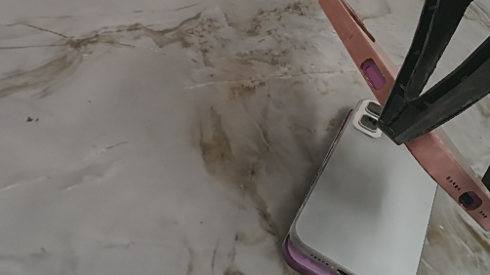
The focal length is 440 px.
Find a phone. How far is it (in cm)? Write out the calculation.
Location: (365, 201)
Opposite edges: (320, 170), (428, 227)
Size in the image = sqrt((428 - 320)^2 + (227 - 170)^2) = 122 px
Real size ≈ 7.1 cm
Depth = focal length * real size / size in the image = 440 * 7.1 / 122 = 25.6 cm
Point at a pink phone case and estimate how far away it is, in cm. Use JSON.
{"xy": [442, 159], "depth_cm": 15.2}
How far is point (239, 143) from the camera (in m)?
0.283
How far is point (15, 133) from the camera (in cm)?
24.2
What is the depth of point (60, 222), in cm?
21.7
